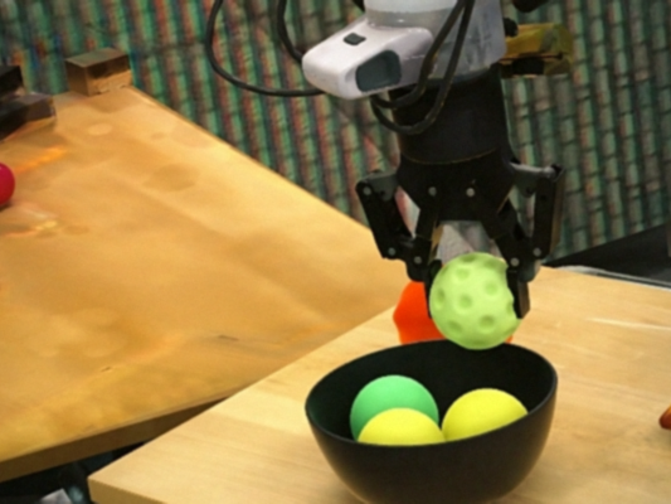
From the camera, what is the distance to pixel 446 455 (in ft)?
4.999

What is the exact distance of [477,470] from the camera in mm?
1536

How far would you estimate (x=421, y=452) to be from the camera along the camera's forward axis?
4.996 ft

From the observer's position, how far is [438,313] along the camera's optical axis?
5.263ft

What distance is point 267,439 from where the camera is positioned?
1.710 m

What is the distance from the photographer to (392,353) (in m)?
1.673

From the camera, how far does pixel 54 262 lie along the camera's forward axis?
2.531 metres

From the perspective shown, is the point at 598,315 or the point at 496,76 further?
the point at 598,315

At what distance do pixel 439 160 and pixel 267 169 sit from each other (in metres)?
1.182

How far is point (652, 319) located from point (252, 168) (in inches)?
38.91

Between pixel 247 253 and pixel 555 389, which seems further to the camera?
pixel 247 253

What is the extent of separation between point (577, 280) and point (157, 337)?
53.1cm

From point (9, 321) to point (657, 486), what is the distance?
3.241 ft

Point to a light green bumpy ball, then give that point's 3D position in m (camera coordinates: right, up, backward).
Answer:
(481, 315), at (0.097, -0.042, -1.589)

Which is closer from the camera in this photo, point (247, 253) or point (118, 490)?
point (118, 490)

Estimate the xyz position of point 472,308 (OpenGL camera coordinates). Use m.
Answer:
(0.091, -0.037, -1.589)

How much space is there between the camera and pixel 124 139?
291.0 cm

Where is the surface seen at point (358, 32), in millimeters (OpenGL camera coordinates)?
(15, 142, -1542)
